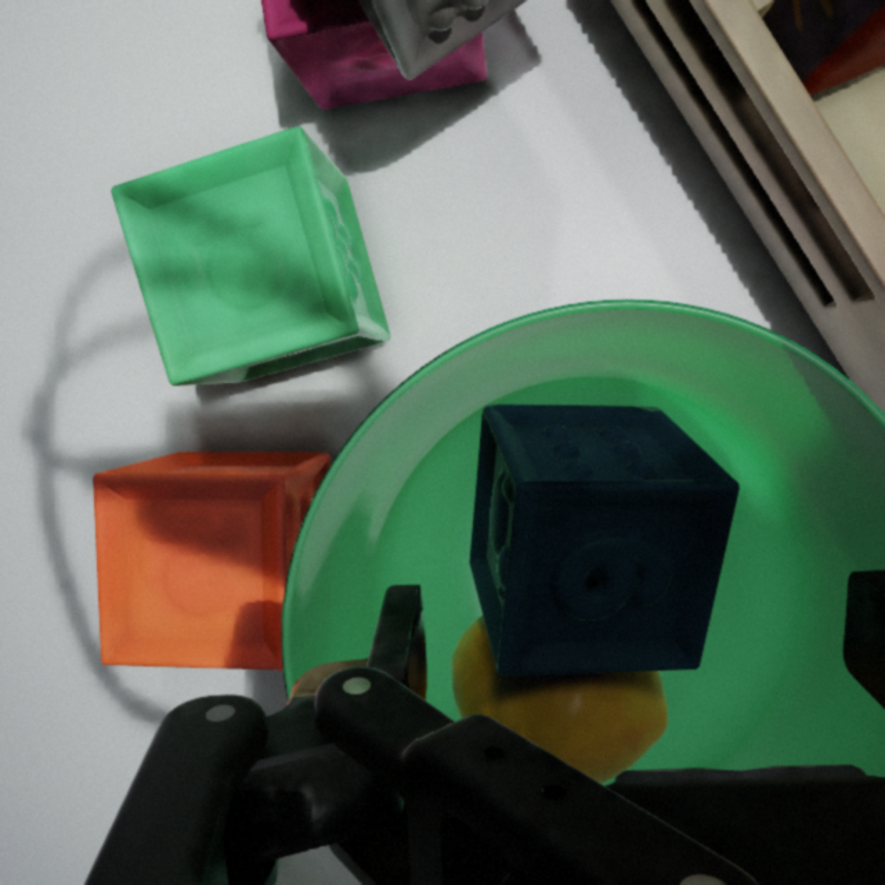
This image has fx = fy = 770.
| left/right shift for the green block near (275,249) | Left: 8.4 cm |
| the dark blue block near (632,560) lateral offset from jaws | Right: 0.6 cm |
| fingertip plane to the green block near (275,249) | 4.9 cm |
| alignment offset from the gripper's centerline to the spot at (274,380) | Left: 9.8 cm and up: 3.3 cm |
